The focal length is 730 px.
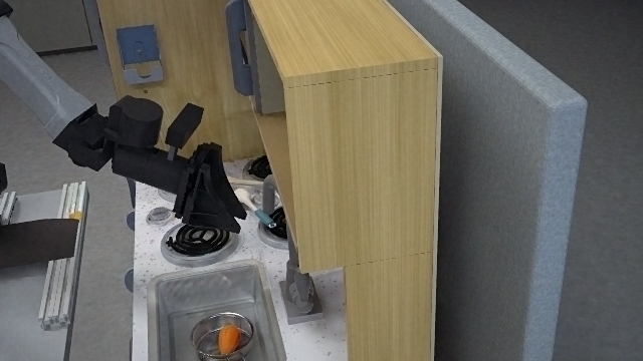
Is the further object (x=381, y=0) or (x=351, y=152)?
(x=381, y=0)

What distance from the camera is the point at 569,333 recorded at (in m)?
1.882

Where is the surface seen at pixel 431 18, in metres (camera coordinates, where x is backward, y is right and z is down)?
(-0.990, 0.148, -0.219)

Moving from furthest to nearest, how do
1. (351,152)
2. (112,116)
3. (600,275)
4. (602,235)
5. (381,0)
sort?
1. (602,235)
2. (600,275)
3. (112,116)
4. (381,0)
5. (351,152)

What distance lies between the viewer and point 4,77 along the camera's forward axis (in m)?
1.064

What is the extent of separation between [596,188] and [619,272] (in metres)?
0.465

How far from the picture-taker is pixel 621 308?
1.953m

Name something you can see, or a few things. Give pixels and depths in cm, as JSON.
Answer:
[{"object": "kitchen utensil", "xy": [263, 217], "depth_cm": 126.8}, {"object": "microwave door", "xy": [247, 86], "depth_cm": 112.6}, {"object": "orange carrot", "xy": [227, 333], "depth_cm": 111.0}]

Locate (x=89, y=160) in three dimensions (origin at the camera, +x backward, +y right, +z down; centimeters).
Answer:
(-106.9, -33.7, -2.8)

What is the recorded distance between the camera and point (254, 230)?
128.7 cm

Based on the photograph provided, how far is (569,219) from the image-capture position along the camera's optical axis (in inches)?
30.03

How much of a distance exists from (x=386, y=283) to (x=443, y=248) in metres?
0.259

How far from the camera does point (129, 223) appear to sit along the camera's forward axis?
1.441m

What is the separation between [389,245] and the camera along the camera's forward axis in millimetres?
831

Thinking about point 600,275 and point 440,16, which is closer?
point 440,16

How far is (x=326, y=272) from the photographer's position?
1172 mm

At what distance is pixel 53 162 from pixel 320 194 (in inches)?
91.33

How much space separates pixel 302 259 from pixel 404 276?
12.7 centimetres
